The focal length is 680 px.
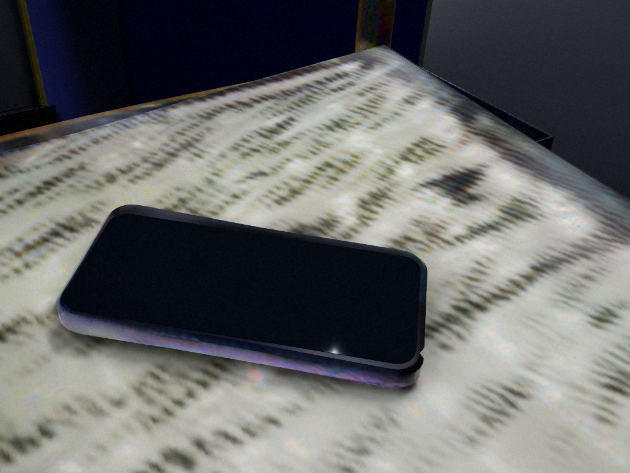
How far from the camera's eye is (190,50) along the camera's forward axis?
565mm

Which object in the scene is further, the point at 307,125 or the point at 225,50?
the point at 225,50

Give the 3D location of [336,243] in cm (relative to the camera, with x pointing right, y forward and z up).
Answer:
(0.9, 29.4, -0.3)

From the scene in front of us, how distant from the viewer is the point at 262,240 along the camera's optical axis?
0.293 meters

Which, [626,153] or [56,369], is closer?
[56,369]

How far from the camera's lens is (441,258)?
310 mm

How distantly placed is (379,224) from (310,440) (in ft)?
0.408

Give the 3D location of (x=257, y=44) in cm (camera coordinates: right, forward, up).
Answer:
(-5.0, 59.9, 16.8)

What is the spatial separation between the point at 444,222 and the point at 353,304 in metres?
0.087

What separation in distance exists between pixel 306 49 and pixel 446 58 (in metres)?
1.239

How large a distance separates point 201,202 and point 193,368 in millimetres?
101

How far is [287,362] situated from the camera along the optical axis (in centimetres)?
25.0

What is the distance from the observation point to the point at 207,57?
577 mm

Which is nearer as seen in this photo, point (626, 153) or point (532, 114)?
point (626, 153)

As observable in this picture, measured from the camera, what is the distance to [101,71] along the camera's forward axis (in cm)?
60.1

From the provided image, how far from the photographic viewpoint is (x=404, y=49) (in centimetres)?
70.3

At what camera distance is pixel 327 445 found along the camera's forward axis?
233mm

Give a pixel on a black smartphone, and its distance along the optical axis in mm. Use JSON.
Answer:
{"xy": [169, 297], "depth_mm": 265}
